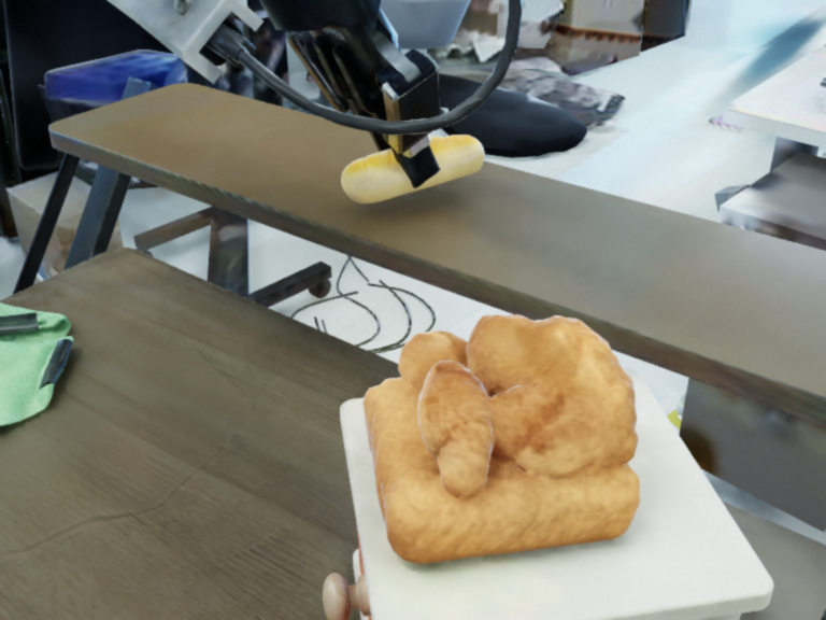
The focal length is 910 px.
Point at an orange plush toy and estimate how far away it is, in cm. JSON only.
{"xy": [538, 466], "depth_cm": 34.4}
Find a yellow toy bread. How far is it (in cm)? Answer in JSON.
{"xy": [367, 185], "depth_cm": 56.0}
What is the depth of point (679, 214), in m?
0.58
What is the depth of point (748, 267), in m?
0.52
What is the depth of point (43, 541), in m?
0.52
